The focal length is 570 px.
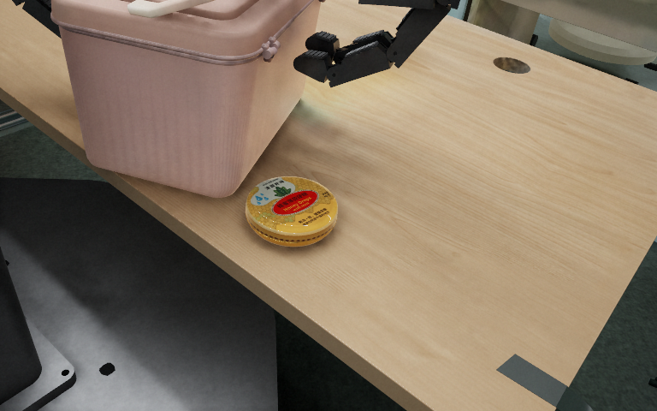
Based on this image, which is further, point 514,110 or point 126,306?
point 514,110

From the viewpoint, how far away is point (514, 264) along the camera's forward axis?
0.44 metres

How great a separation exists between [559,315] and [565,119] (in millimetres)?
313

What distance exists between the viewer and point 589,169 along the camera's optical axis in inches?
22.12

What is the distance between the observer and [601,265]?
0.45 metres

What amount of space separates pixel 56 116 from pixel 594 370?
1.02m

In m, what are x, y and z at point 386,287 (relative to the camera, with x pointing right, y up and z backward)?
(0.041, -0.059, -0.407)

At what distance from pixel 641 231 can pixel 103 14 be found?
18.19 inches

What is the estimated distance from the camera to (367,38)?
1.546 feet

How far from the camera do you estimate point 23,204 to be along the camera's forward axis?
0.67 m

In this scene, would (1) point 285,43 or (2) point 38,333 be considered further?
(2) point 38,333

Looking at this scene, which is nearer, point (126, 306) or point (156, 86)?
point (156, 86)

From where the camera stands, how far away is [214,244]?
42.3 cm

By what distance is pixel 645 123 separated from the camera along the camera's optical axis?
0.65 m

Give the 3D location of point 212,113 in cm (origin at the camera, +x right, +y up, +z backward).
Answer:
(-8.4, 6.6, -40.9)

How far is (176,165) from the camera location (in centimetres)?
45.1

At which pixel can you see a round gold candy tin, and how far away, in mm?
(302, 212), 430 mm

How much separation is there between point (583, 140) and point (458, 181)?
0.18m
